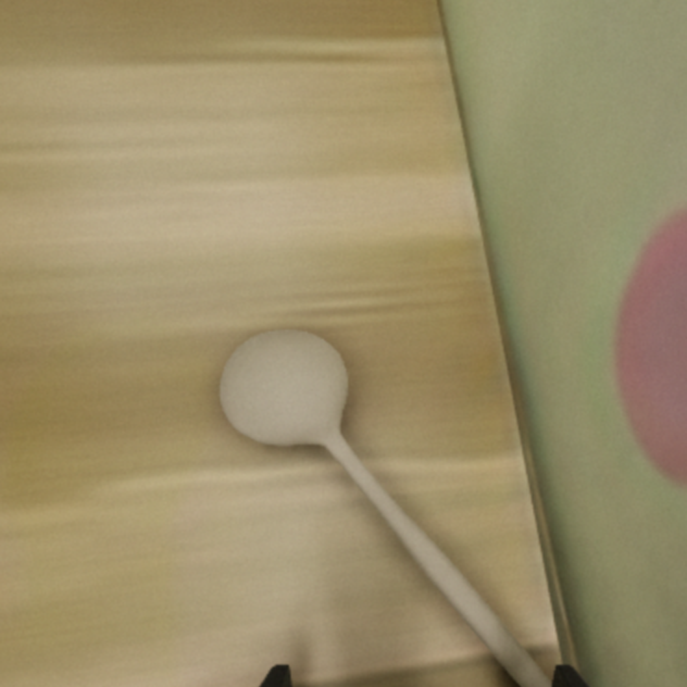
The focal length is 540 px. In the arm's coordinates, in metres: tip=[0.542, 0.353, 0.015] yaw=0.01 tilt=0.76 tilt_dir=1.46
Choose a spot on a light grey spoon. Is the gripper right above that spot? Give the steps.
Light grey spoon: at (304, 373)
Where the gripper would land: (395, 644)
Offset right in the picture ≈ -0.030 m
Offset up in the picture ≈ 0.079 m
Picture right, in the arm's axes = (cos(yaw), sin(yaw)) = (cos(0.01), sin(0.01)) = (1.000, 0.010)
Picture up, in the arm's axes = (-sin(yaw), cos(yaw)) = (-0.010, 1.000)
Move = offset right × picture right + offset up × picture up = -0.030 × (1.000, 0.010) + 0.079 × (-0.010, 1.000) = (-0.031, 0.079) m
Goal = tip + move = (0.542, 0.353) + (-0.031, 0.079) = (0.511, 0.432) m
Distance to move = √((-0.031)² + 0.079²) = 0.085 m
Lined up (within 0.02 m)? 0.085 ≥ 0.02, so no
